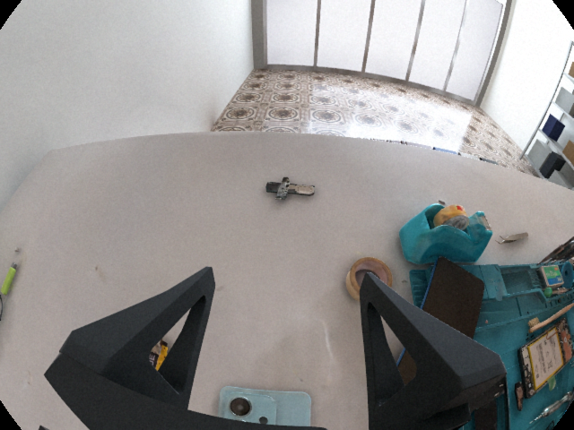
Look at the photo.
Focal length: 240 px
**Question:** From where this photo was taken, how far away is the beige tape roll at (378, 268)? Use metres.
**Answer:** approx. 0.232 m

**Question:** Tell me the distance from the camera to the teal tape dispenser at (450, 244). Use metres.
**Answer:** approx. 0.220 m

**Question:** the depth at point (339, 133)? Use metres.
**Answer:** approx. 1.836 m

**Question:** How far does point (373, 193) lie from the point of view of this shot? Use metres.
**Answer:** approx. 0.320 m

